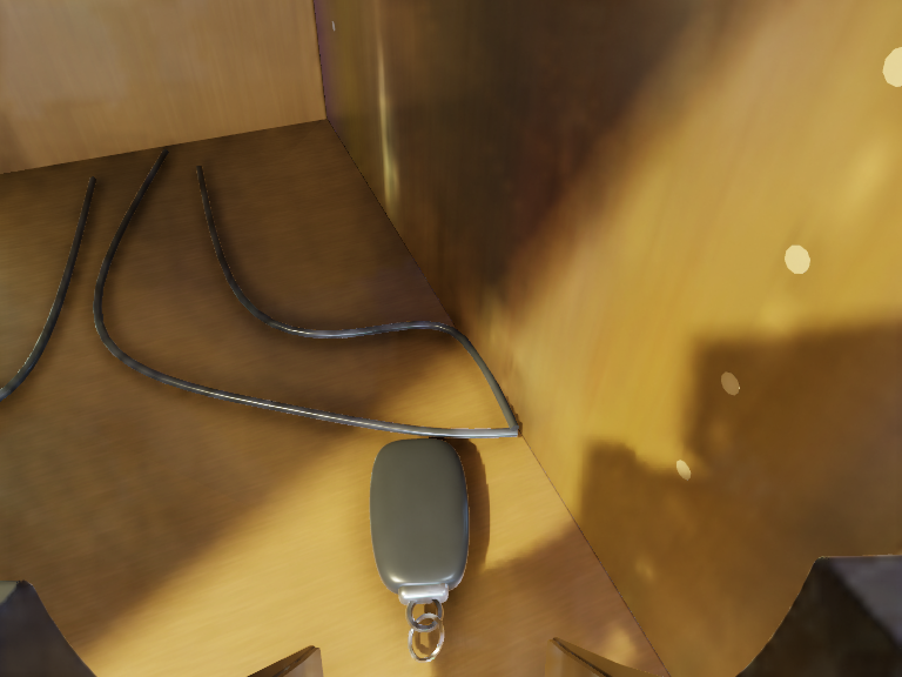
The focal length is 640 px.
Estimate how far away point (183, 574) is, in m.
0.201
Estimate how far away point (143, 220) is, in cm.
32.9
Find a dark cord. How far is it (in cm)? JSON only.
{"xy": [215, 239], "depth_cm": 31.3}
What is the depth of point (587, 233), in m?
0.162
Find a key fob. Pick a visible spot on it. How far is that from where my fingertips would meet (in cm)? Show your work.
Where the fingertips would meet: pixel (434, 657), depth ≈ 15.0 cm
Key fob: pixel (403, 535), depth ≈ 19.8 cm
Forward = object depth - fingertip depth = 19.8 - 15.0 = 4.8 cm
Right of the fingertips ≈ -1.1 cm
Down from the fingertips ≈ -1.4 cm
Distance = √(forward² + right² + down²) = √(4.8² + (-1.1)² + (-1.4)²) = 5.1 cm
